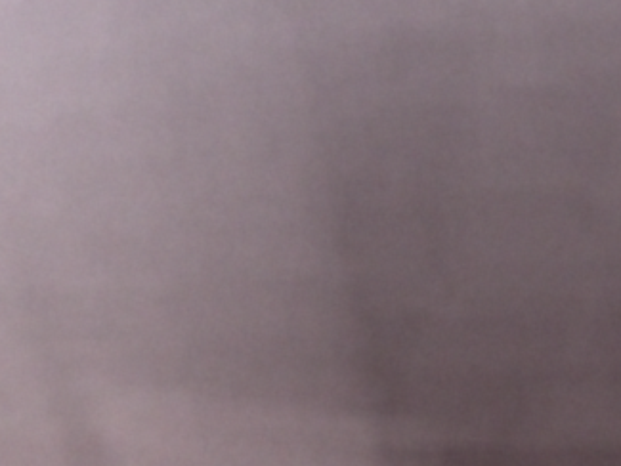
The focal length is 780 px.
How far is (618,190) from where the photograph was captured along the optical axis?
0.028 metres

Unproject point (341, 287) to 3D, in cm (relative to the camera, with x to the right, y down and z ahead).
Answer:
(0.1, 0.2, 3.1)

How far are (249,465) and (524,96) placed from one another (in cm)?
2.1

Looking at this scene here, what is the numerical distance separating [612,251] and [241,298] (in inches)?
0.56

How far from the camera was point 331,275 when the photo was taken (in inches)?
1.20

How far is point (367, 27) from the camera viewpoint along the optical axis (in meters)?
0.026

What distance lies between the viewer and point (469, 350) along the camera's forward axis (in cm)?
3.2

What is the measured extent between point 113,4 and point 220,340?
1.4 cm

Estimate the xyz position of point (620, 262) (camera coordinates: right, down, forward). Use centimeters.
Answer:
(1.1, 0.1, 2.9)

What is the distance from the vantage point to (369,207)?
29mm

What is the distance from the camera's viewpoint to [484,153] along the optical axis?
2.7cm

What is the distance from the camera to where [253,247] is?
30 millimetres

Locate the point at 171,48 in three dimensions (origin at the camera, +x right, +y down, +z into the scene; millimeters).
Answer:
(-5, -6, 27)

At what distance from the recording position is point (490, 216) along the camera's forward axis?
29 mm

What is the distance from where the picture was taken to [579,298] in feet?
0.098

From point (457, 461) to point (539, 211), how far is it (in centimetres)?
1.3
